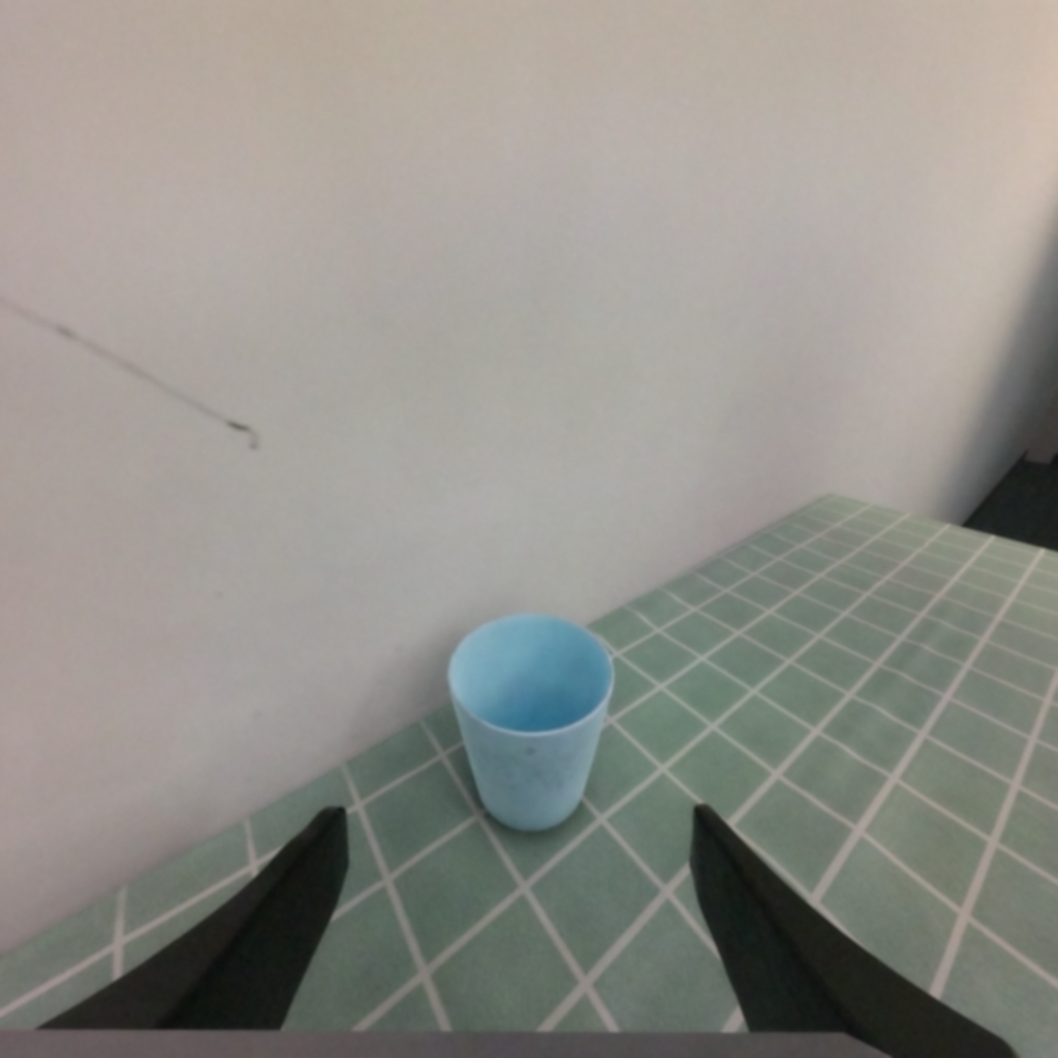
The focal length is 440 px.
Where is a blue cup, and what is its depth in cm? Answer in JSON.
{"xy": [565, 675], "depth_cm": 23.7}
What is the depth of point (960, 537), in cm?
48.8
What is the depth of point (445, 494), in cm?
23.0
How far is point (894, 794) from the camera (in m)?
0.227
